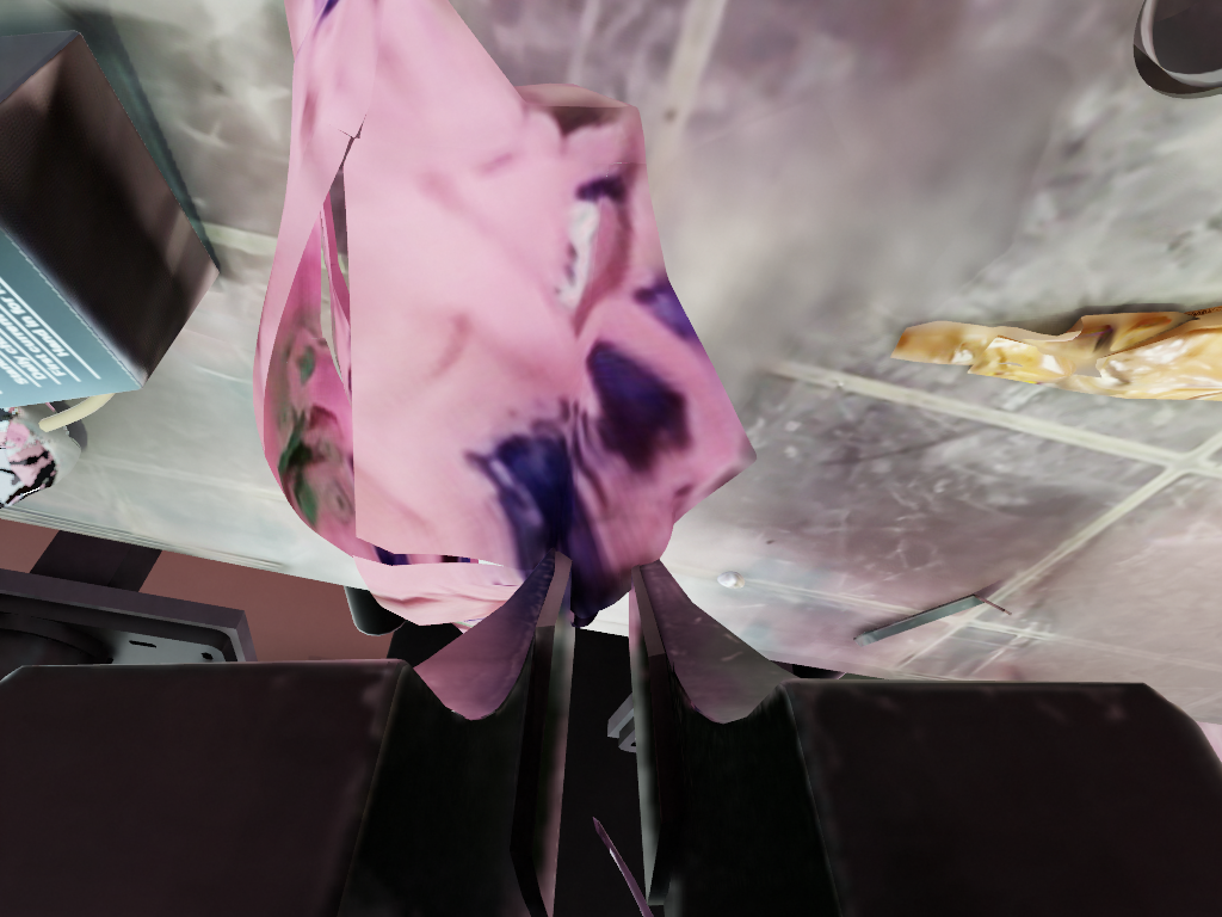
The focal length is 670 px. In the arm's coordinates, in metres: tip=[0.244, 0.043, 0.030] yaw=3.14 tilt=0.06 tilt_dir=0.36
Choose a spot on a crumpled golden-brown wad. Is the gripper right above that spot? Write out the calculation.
Crumpled golden-brown wad: pixel (1173, 354)
Going straight down, the gripper lands at: (621, 262)
Error right in the picture: about 0.179 m
Error up in the picture: about -0.019 m
Picture right, in the arm's axes = (cos(yaw), sin(yaw)) = (cos(3.14), sin(3.14)) = (-1.000, 0.002)
Picture up, in the arm's axes = (-sin(yaw), cos(yaw)) = (-0.002, -1.000)
Move = error right * picture right + error up * picture up = 0.179 * (-1.000, 0.002) + (-0.019) * (-0.002, -1.000) = (-0.179, 0.019) m
Goal = tip + move = (0.244, 0.043) + (-0.179, 0.019) = (0.065, 0.062) m
Distance to move = sqrt((-0.179)^2 + 0.019^2) = 0.180 m
Lined up (within 0.02 m)? 0.180 >= 0.02, so no
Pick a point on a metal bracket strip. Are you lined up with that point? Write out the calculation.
Metal bracket strip: pixel (952, 609)
Going straight down, the gripper lands at: (621, 262)
Error right in the picture: about 0.183 m
Error up in the picture: about -0.200 m
Picture right, in the arm's axes = (cos(yaw), sin(yaw)) = (cos(3.14), sin(3.14)) = (-1.000, 0.002)
Picture up, in the arm's axes = (-sin(yaw), cos(yaw)) = (-0.002, -1.000)
Move = error right * picture right + error up * picture up = 0.183 * (-1.000, 0.002) + (-0.200) * (-0.002, -1.000) = (-0.183, 0.200) m
Goal = tip + move = (0.244, 0.043) + (-0.183, 0.200) = (0.061, 0.243) m
Distance to move = sqrt((-0.183)^2 + 0.200^2) = 0.271 m
Lined up (within 0.02 m)? 0.271 >= 0.02, so no
